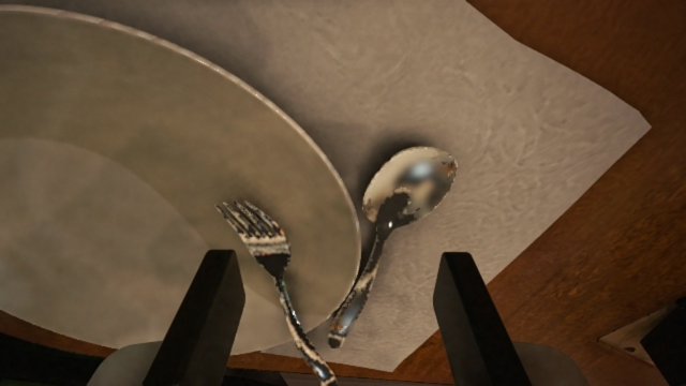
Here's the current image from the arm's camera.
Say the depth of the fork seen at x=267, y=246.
195 millimetres
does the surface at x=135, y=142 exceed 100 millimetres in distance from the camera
yes
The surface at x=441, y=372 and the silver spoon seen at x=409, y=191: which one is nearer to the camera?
the silver spoon seen at x=409, y=191
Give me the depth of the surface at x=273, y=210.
180 millimetres
